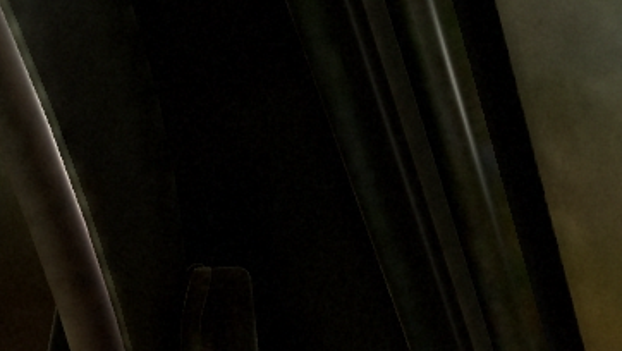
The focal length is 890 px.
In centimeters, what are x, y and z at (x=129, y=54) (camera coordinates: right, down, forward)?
(-1.6, -1.1, 7.9)

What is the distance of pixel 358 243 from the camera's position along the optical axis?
0.572 feet

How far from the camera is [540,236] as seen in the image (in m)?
0.131

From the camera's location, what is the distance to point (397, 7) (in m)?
0.114

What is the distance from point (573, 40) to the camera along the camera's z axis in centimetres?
10.1

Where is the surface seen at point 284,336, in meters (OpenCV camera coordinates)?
(-0.006, 0.035, 0.193)

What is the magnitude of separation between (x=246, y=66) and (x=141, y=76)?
0.084 m

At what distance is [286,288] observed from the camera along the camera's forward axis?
0.612 feet

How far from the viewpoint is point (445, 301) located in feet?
0.373

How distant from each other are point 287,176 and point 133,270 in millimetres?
103

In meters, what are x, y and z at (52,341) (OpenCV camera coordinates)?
(-0.025, 0.016, 0.082)

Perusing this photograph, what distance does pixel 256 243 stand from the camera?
18.3 centimetres

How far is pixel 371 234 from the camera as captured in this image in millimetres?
113

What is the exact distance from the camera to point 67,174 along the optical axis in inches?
2.01

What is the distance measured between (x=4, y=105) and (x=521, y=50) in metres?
0.068

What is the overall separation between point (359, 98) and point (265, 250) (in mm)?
84
